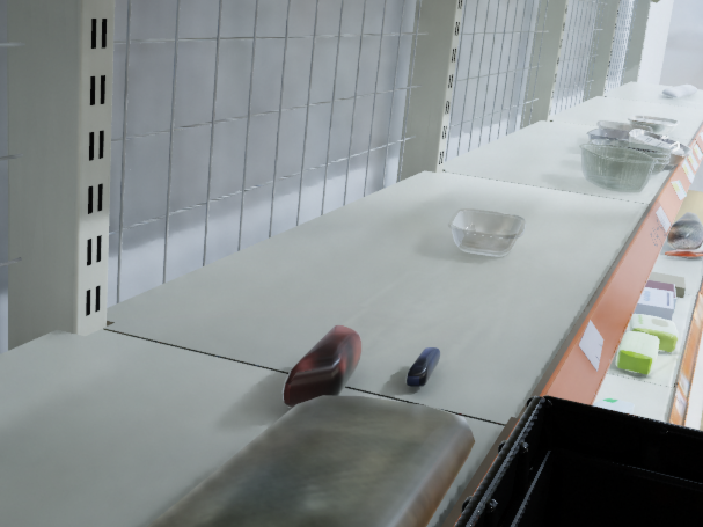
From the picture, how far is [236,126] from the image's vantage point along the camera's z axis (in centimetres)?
93.2

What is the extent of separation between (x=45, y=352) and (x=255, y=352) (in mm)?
125

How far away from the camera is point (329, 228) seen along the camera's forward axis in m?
0.959

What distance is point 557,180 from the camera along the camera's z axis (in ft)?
4.411

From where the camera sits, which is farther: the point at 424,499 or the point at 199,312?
the point at 199,312

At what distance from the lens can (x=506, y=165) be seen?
1.427 meters

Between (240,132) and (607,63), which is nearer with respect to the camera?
(240,132)

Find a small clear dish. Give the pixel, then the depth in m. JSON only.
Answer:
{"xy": [470, 221], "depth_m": 0.987}

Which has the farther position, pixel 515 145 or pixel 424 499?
pixel 515 145

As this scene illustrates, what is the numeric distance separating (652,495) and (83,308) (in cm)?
41.2

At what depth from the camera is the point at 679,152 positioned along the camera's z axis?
1.571m

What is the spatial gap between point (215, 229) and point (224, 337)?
29.8 centimetres

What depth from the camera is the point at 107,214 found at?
0.635 metres

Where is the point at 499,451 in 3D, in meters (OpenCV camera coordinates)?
(0.044, 0.056, 0.297)

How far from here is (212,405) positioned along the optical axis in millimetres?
543

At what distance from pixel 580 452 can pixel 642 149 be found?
47.51 inches

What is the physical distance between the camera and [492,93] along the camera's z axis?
183.2 centimetres

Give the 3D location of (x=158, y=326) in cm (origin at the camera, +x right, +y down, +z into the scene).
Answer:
(-12.7, 4.1, 65.6)
